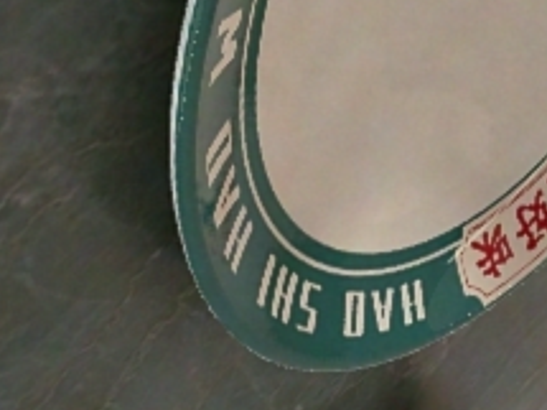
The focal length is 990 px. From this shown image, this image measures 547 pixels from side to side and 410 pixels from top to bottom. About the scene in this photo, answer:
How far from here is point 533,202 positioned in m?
0.26

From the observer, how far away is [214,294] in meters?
0.17

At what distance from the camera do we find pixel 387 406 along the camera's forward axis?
304mm

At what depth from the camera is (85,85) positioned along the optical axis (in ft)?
0.52

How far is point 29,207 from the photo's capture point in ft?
0.54

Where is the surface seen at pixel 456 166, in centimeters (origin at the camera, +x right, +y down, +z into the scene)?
(4.3, -0.9, 23.4)

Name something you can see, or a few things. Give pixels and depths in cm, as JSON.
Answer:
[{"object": "white plate", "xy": [449, 103], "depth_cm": 21.7}]

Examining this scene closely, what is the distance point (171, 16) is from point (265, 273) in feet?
0.18

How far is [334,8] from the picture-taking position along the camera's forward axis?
0.575ft

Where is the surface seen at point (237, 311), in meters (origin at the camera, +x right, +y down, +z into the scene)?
(-0.006, 0.020, 0.180)

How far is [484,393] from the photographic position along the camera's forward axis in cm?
35.3

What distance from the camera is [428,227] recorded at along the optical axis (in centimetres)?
23.7
